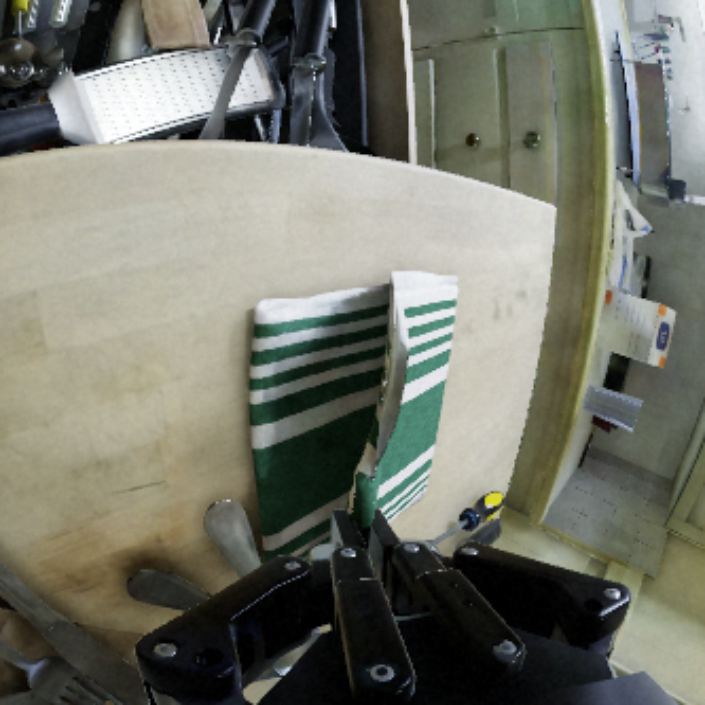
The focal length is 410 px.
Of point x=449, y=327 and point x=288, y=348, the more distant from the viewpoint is point x=449, y=327.
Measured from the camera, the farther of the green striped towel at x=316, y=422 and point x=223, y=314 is the green striped towel at x=316, y=422.
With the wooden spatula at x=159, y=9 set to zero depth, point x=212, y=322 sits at -1.4 inches.
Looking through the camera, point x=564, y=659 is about 2.5 inches away.
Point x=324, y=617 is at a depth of 4.0 inches.
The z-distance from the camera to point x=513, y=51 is 27.2 inches.
